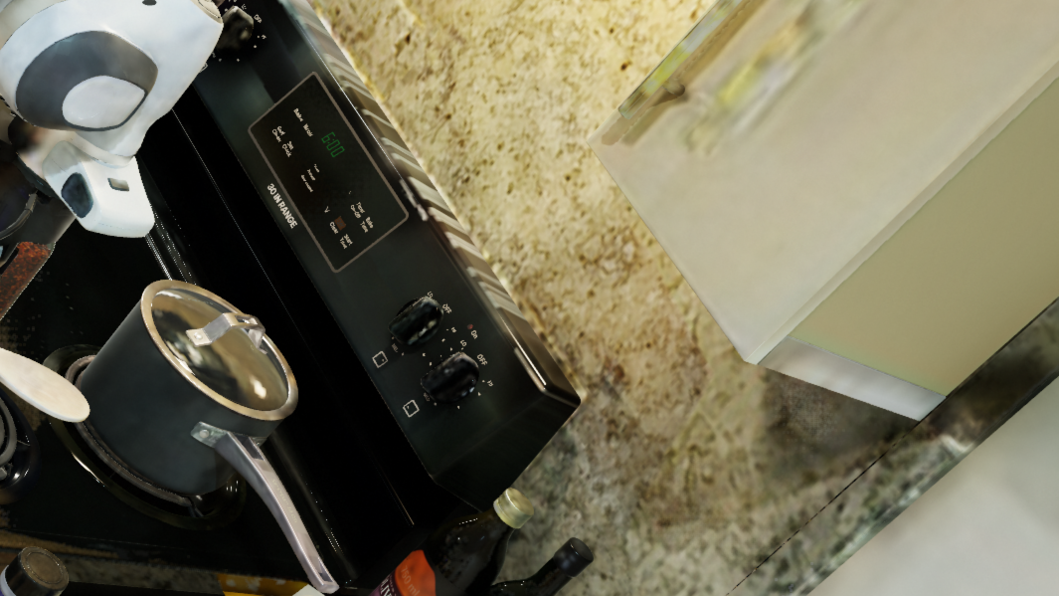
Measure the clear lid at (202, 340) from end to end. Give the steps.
Real span ≈ 17.6 cm
Opposite edges: (141, 306), (298, 393)
Span in the image = √((298 − 141)² + (393 − 306)²) = 179 px
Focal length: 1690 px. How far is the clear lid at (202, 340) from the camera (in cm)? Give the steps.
Depth = focal length × real span ÷ span in the image = 1690 × 17.6 ÷ 179 = 166.2 cm
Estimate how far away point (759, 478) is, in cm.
151.0
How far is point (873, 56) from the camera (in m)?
1.162
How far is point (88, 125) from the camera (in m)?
1.179
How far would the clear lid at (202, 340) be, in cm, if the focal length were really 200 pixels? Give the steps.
Depth = focal length × real span ÷ span in the image = 200 × 17.6 ÷ 179 = 19.7 cm
